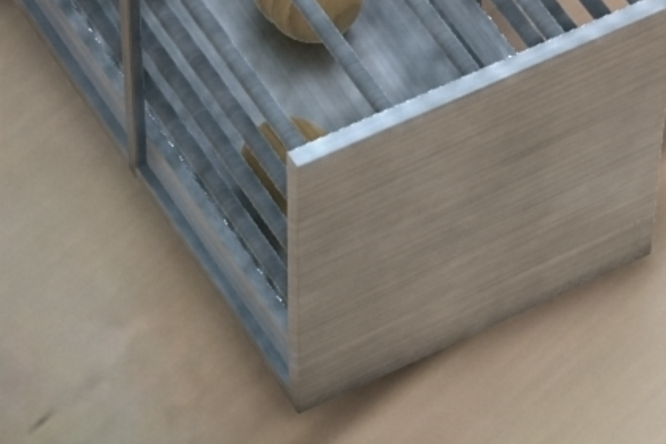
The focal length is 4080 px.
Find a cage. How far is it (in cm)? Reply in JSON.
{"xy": [452, 249], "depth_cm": 55.7}
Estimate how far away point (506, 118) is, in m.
0.542
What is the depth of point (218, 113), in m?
0.596
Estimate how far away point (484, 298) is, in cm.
57.0
